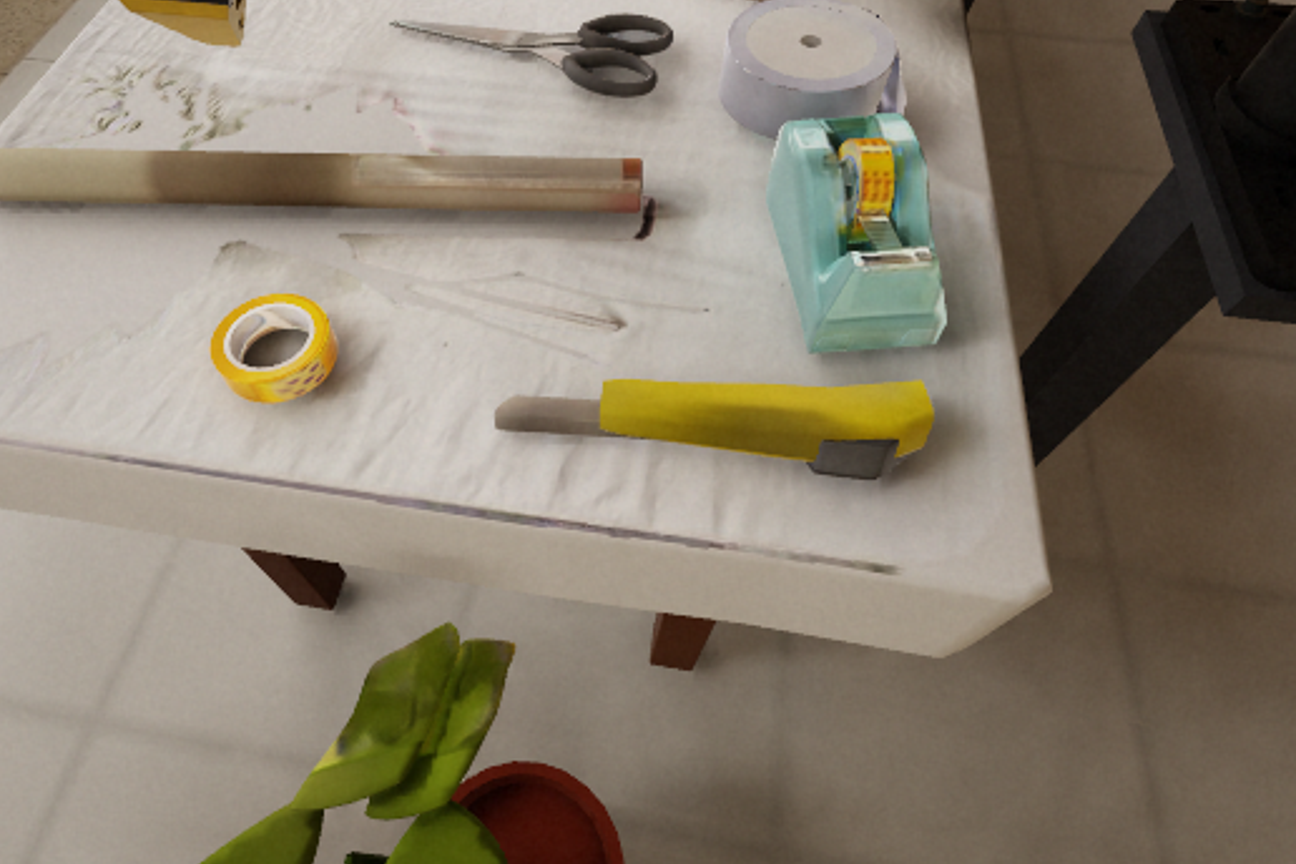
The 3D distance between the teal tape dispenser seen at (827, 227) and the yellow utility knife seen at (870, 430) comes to 9.3 cm.
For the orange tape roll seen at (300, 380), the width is 4.7 cm.
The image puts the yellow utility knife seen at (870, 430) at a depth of 26.0 cm.
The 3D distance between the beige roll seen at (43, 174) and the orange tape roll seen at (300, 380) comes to 17.8 cm.
